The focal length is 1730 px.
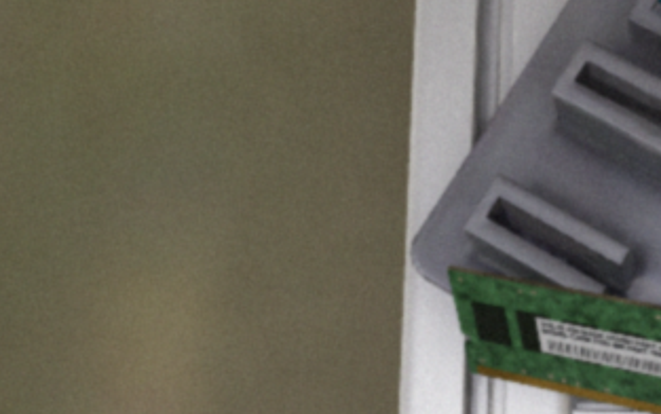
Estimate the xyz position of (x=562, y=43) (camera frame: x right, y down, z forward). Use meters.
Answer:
(0.055, -0.039, 0.410)

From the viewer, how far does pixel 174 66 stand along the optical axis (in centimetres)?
127.5

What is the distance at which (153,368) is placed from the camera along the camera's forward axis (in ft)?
3.974

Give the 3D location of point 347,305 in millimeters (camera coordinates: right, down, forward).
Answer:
(12, 68, 1195)

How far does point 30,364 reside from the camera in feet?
4.040

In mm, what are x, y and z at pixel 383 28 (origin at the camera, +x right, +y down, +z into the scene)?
(38, -128, 1249)

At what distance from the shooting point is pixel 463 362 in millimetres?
399

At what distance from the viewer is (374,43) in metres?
1.247

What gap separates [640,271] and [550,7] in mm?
71

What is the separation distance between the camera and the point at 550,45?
41.1cm

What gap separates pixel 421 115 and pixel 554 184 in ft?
0.127

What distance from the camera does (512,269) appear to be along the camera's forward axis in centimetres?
38.7

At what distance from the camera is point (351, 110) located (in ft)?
4.055

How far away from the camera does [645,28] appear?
15.57 inches
